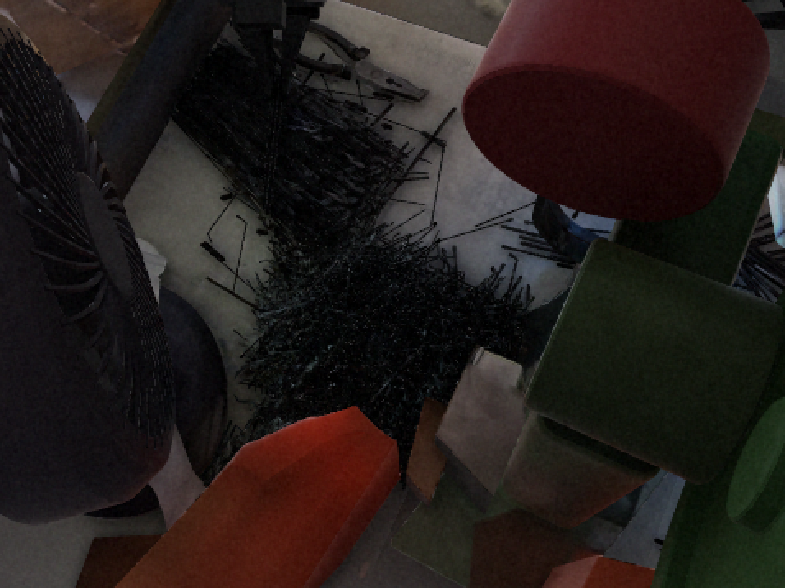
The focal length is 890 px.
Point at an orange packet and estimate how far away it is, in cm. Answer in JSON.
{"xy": [268, 549], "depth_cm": 72.4}
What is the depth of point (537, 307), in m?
0.821
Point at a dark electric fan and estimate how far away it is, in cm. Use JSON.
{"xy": [35, 263], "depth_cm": 47.4}
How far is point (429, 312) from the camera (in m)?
0.804
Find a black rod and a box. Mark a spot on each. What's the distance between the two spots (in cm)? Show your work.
Black rod: at (275, 153), depth ≈ 90.9 cm
Box: at (485, 408), depth ≈ 71.6 cm
Gap in the image plane ≈ 28.2 cm
Depth gap = 90.9 - 71.6 = 19.3 cm
Distance = √(gap in the image plane² + depth gap²) = √(28.2² + 19.3²) = 34.2 cm
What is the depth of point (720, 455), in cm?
43.5
